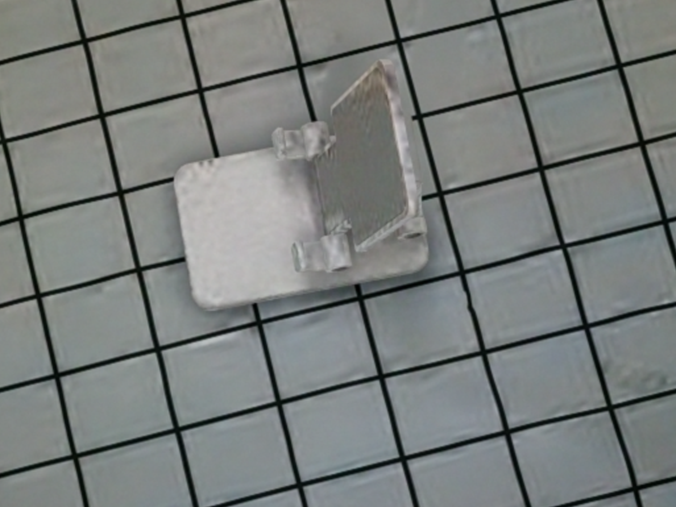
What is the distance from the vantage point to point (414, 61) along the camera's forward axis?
2.775 feet

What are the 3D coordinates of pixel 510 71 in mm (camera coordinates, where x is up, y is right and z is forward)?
(84, 80, 844)

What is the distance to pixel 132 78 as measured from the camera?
33.38 inches

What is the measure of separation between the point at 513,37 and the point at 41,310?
0.827 ft

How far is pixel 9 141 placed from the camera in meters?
0.845

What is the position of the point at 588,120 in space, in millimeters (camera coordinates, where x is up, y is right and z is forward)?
(61, 115, 836)

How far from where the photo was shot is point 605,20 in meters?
0.846

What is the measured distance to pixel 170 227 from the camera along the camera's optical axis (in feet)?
2.738

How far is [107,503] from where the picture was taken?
809 millimetres

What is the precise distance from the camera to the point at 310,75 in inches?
33.30

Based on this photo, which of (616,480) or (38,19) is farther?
(38,19)

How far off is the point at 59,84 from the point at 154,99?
0.046m

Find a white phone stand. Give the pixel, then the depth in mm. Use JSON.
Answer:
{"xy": [309, 200], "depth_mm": 827}

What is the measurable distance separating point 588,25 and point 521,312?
0.140 metres

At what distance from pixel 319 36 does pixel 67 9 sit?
120 millimetres

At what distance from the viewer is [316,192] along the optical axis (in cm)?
82.7
